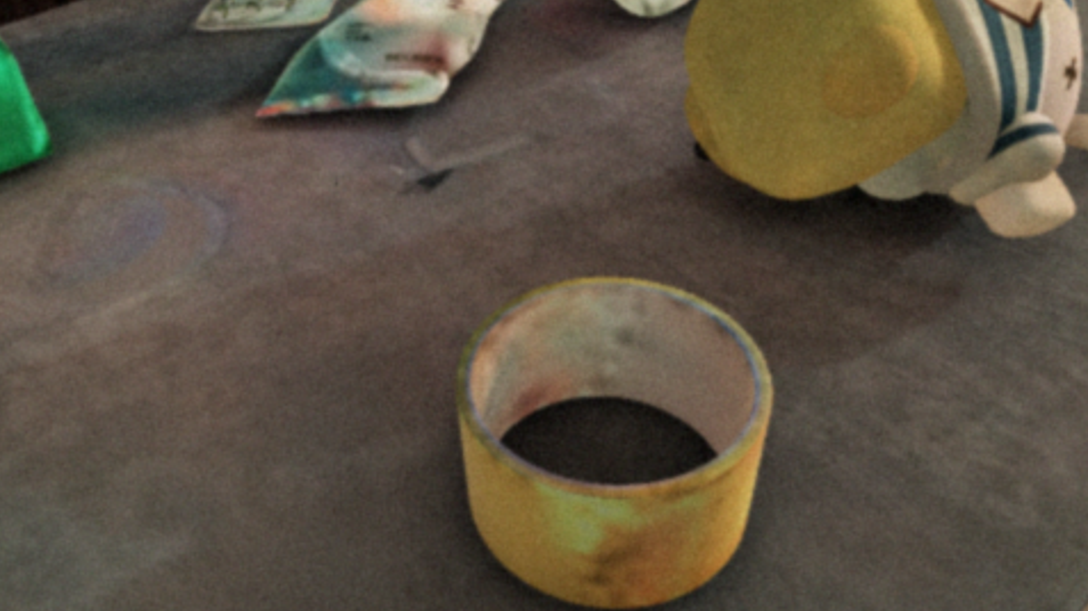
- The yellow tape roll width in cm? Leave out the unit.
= 7.7
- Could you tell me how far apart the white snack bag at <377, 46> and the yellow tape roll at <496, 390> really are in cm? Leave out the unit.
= 27.8
